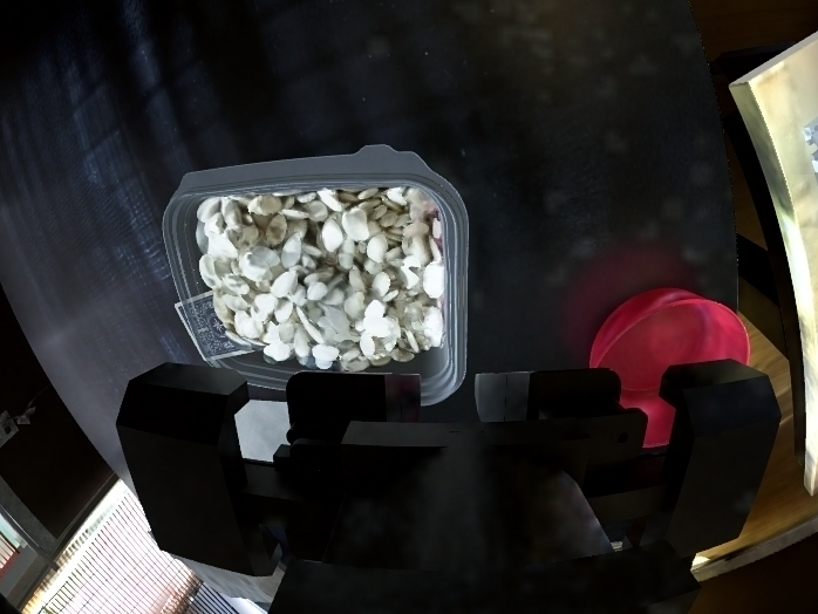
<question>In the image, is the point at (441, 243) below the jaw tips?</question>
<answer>No.</answer>
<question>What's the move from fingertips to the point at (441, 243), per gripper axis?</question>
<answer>0.2 centimeters left, 6.2 centimeters up and 5.4 centimeters forward, relative to the hand.</answer>
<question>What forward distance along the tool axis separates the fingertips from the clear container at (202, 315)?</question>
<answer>Close to 6.0 centimeters.</answer>
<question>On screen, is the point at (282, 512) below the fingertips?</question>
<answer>Yes.</answer>
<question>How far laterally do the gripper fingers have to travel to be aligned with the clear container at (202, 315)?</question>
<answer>For the clear container at (202, 315): 16.1 centimeters left.</answer>
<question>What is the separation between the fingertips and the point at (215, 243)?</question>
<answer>It measures 15.8 centimeters.</answer>
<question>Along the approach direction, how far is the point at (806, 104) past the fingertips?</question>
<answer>2.1 centimeters or so.</answer>
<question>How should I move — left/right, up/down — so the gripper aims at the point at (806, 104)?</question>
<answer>Just 26.8 centimeters right and 17.3 centimeters up.</answer>
